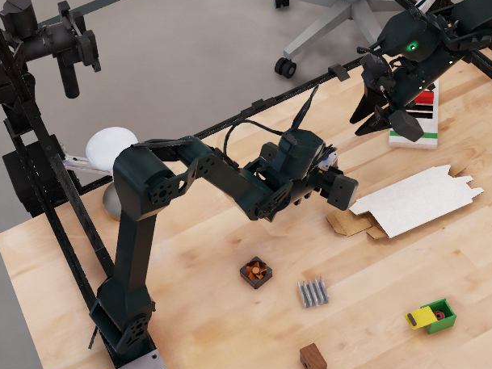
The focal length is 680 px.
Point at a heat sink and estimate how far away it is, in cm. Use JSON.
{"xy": [317, 294], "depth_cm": 115.2}
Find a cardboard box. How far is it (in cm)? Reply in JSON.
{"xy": [435, 195], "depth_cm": 120.2}
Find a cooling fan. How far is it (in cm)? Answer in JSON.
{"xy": [246, 272], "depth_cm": 120.1}
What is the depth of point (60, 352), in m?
1.175
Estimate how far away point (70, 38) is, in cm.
140.1
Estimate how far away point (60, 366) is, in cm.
116.0
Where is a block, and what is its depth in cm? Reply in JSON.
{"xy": [317, 365], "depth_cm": 104.1}
